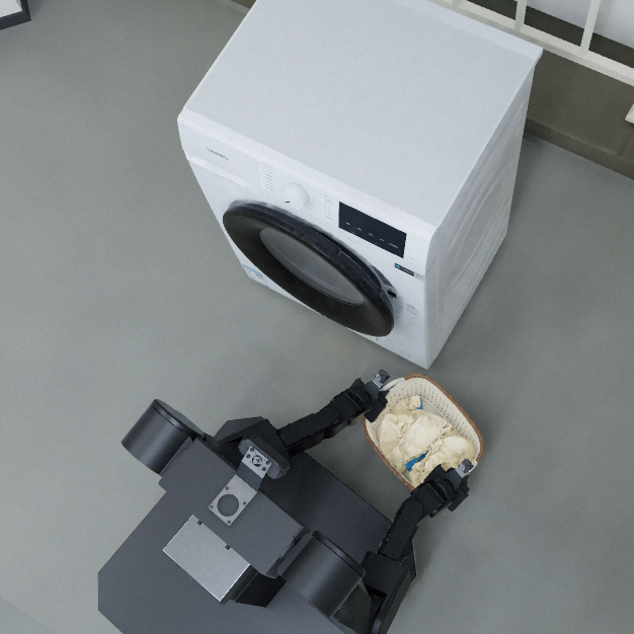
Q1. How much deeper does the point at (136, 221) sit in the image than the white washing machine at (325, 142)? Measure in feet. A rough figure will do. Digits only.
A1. 3

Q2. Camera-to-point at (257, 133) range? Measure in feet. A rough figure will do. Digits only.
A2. 6

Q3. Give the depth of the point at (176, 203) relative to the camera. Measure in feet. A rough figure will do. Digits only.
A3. 9

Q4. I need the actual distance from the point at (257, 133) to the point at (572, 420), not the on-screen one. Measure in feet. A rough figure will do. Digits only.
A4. 4

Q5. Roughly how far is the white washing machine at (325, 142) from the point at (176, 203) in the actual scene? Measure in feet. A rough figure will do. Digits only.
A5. 4

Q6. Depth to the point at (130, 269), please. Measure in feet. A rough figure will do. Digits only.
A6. 9

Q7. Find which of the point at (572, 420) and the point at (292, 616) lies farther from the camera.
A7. point at (572, 420)

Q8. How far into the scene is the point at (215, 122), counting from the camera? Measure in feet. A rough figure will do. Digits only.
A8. 6

